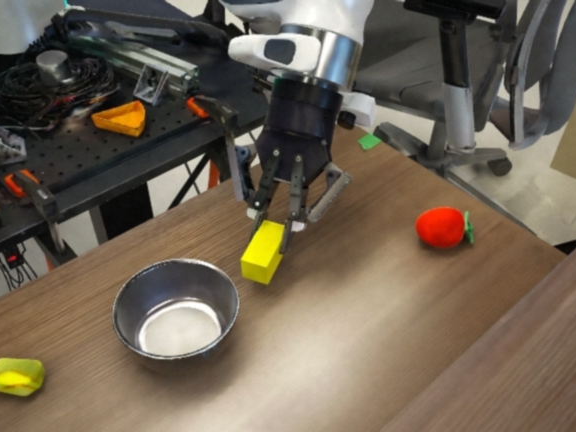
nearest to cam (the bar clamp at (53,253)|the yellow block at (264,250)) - The yellow block
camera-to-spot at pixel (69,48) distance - 96.4 cm
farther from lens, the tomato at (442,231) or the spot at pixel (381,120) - The spot at pixel (381,120)
